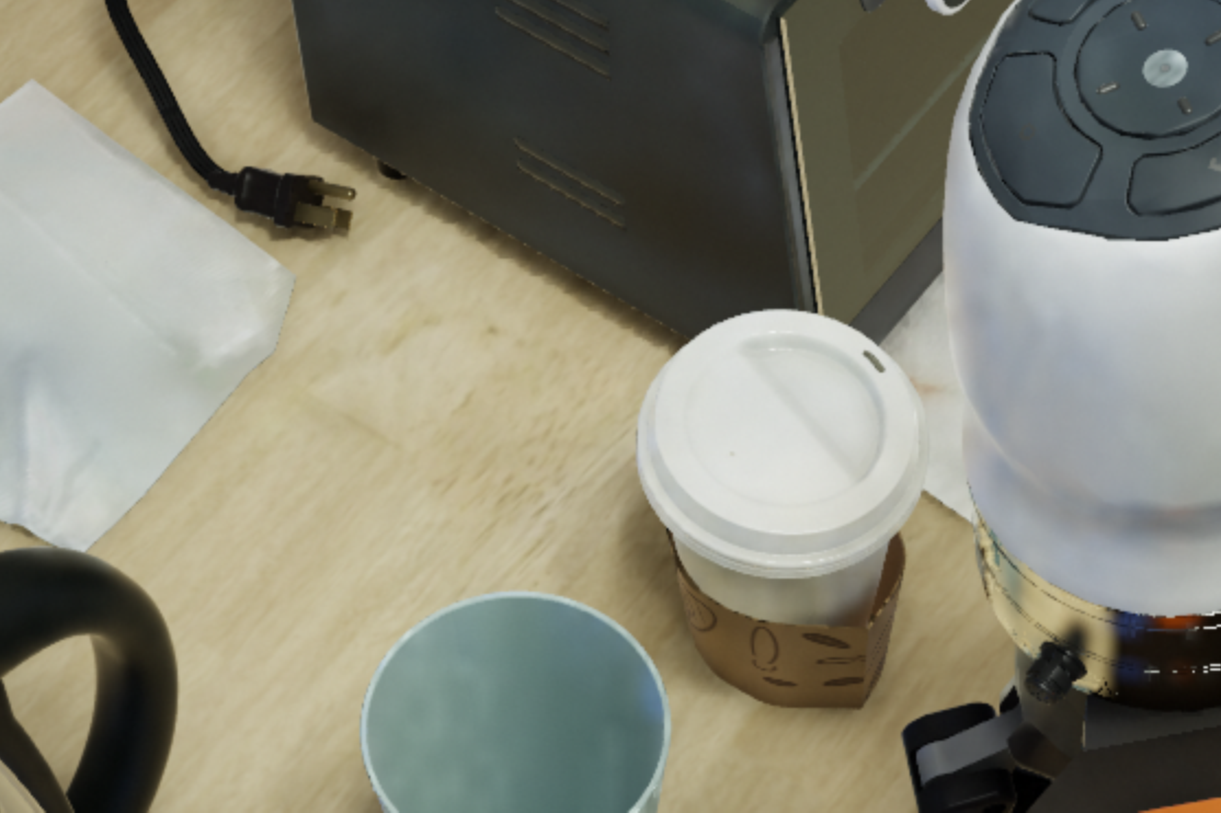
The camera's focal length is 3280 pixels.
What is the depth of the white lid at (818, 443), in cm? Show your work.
Physical size: about 9.0 cm
Endpoints: (635, 443), (928, 443)
Size in the image = 928 - 635 = 293 px
Depth = focal length * physical size / size in the image = 3280 * 9.0 / 293 = 100.8 cm
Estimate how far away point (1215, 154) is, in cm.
57.8
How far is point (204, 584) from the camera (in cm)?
110.9
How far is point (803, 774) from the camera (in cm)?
106.2
